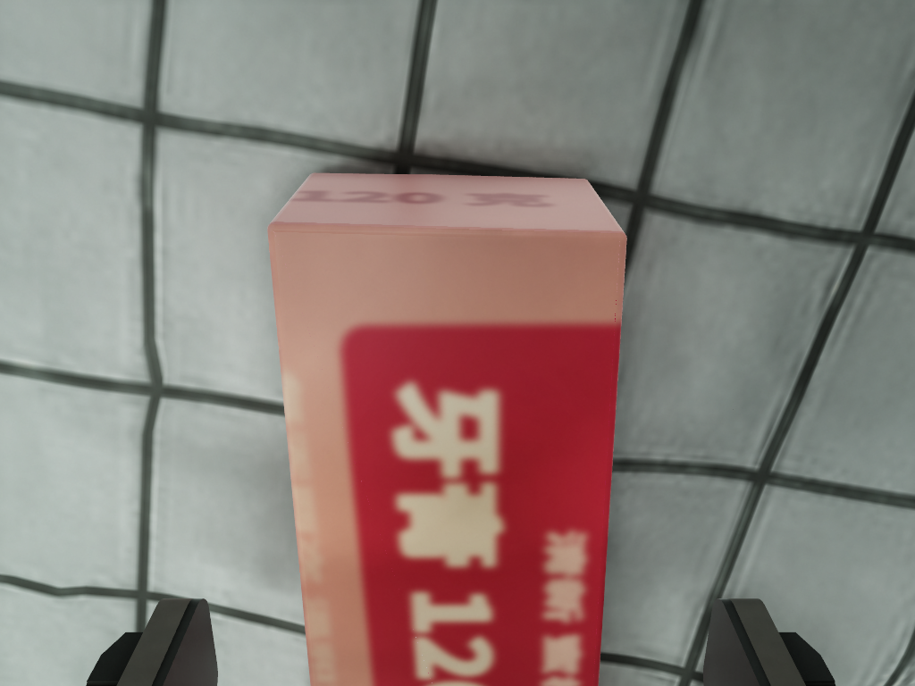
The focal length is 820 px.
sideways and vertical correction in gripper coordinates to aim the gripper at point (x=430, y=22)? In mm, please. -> Left by 4 millimetres and up by 98 millimetres
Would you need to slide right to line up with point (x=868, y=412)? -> Yes
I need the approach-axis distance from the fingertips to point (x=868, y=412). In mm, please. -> Roughly 18 millimetres
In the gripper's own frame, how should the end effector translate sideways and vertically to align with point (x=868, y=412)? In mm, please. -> Right by 75 millimetres and up by 32 millimetres
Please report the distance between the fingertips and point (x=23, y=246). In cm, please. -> Roughly 9.7 centimetres
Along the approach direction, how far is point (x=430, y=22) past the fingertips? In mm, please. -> Roughly 12 millimetres
